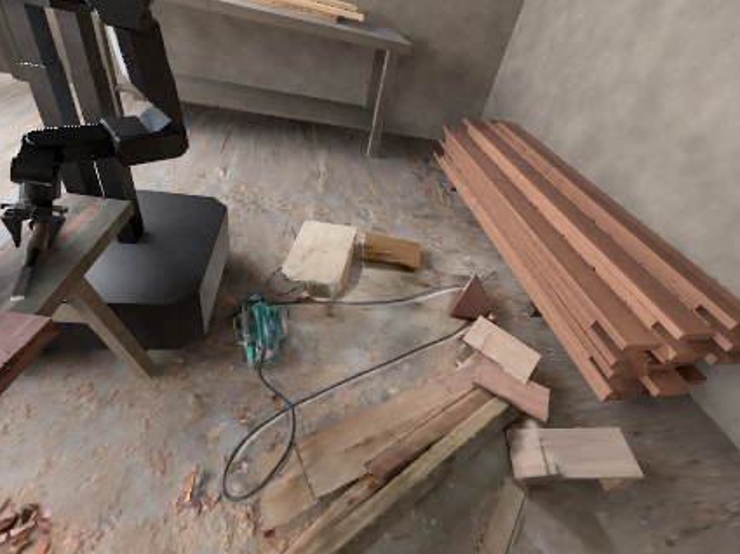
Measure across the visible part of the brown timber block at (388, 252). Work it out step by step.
Actual size ≈ 29.0 cm
Edges: (362, 249), (419, 257)
Apparent size = √((419 − 362)² + (257 − 249)²) = 58 px
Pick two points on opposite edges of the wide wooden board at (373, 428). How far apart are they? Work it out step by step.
Actual size ≈ 82.2 cm
Edges: (261, 498), (481, 362)
Apparent size = √((481 − 261)² + (498 − 362)²) = 259 px
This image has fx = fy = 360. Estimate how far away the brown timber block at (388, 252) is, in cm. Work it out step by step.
Distance = focal length × actual size ÷ apparent size = 360 × 29.0 ÷ 58 = 180.0 cm
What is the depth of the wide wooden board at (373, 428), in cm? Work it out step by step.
Distance = focal length × actual size ÷ apparent size = 360 × 82.2 ÷ 259 = 114.3 cm
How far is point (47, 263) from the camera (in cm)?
82.0
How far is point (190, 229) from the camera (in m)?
1.29
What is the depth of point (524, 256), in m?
1.78
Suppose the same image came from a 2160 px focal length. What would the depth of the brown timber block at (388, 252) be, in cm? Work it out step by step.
Distance = focal length × actual size ÷ apparent size = 2160 × 29.0 ÷ 58 = 1080.0 cm
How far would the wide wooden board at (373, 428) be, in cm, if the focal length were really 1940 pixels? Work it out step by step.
Distance = focal length × actual size ÷ apparent size = 1940 × 82.2 ÷ 259 = 615.7 cm
